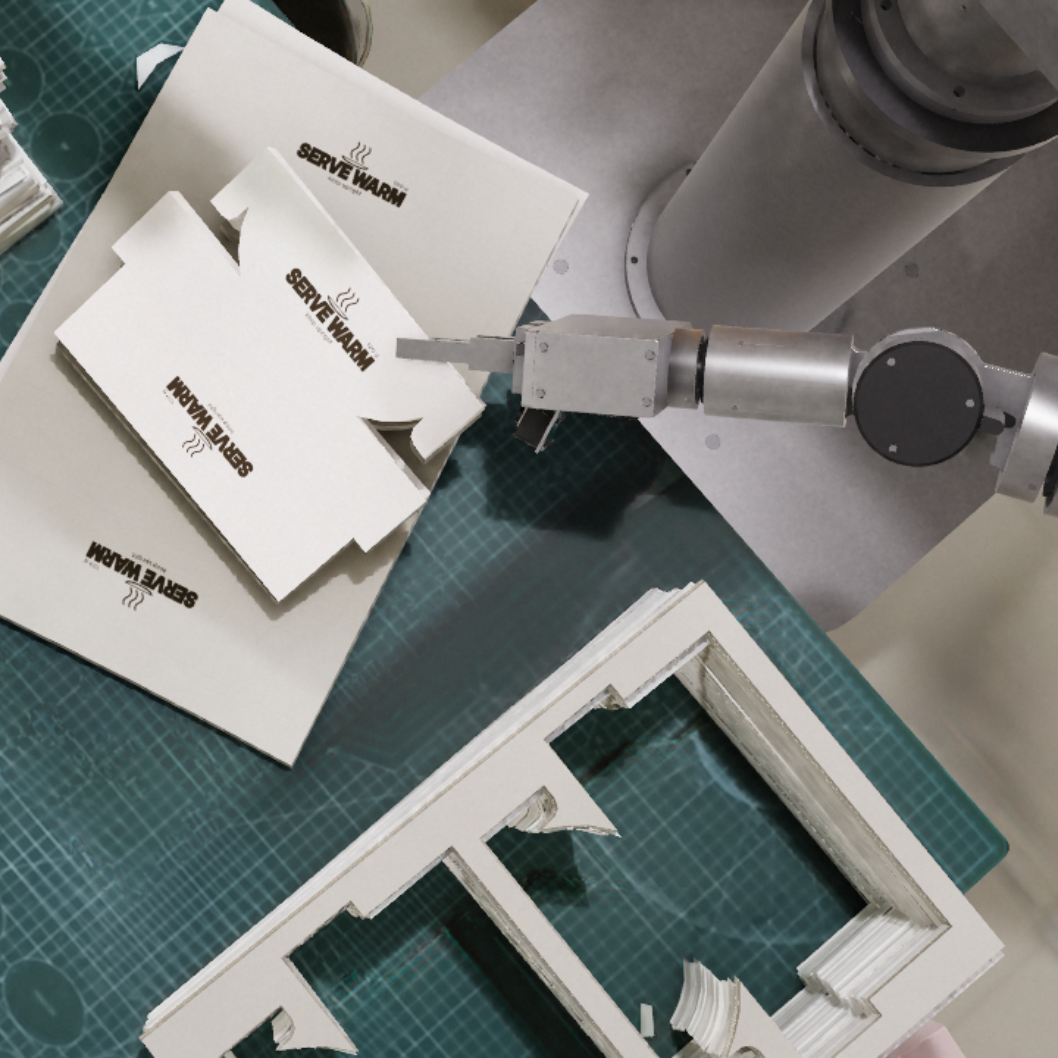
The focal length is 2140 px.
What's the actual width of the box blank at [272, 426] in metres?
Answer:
about 0.24 metres
